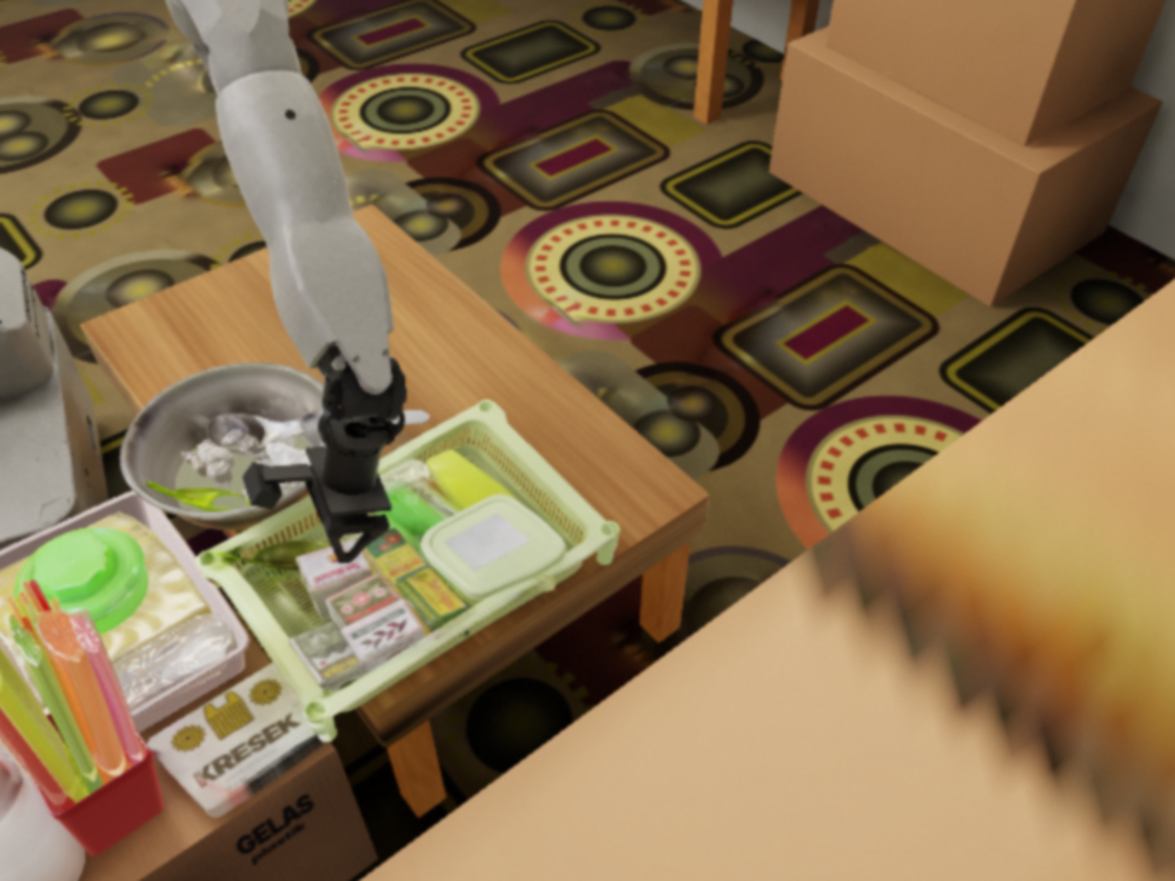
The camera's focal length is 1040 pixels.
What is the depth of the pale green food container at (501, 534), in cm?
121.9
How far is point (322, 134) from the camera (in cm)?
102.7
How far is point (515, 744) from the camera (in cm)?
145.2
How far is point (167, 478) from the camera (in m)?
1.327
